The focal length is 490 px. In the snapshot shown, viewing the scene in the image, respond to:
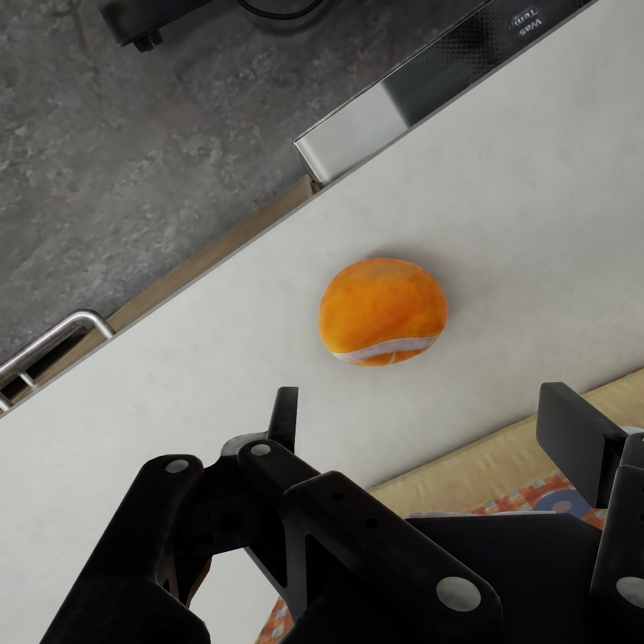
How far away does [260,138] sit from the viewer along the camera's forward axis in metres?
1.024

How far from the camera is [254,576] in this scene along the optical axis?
28.7 cm

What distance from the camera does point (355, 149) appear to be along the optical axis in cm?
27.2

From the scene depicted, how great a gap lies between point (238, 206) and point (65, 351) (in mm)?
454

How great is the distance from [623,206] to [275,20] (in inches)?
36.82

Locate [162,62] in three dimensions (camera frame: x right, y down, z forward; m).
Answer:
(-0.318, -0.517, 0.971)

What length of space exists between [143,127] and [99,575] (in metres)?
1.084

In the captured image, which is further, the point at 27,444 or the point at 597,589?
the point at 27,444

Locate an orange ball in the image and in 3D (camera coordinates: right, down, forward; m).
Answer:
[377,296], at (0.021, -0.010, 0.183)

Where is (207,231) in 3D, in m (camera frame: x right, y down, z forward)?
(-0.255, -0.200, 1.082)

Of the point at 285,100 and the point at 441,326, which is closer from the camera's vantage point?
the point at 441,326

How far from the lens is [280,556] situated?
111 millimetres

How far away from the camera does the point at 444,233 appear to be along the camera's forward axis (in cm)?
22.7

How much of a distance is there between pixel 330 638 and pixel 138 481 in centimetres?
5.3

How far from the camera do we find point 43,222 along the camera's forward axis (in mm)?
1062

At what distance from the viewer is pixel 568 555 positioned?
0.083 m

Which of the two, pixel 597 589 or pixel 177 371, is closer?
pixel 597 589

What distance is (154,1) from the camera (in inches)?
32.29
